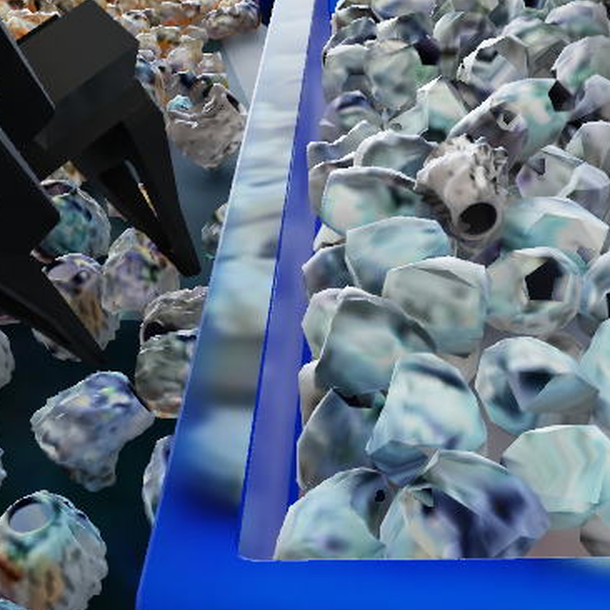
Would you say the grey white hollow lumps near (595, 45) lies more than 800 mm from where the camera is?
no
What depth does the camera see the point at (239, 285) at? Report lengths in mm.
363
What's the distance to the point at (242, 117) from the camera position? Report lengths in mm.
569
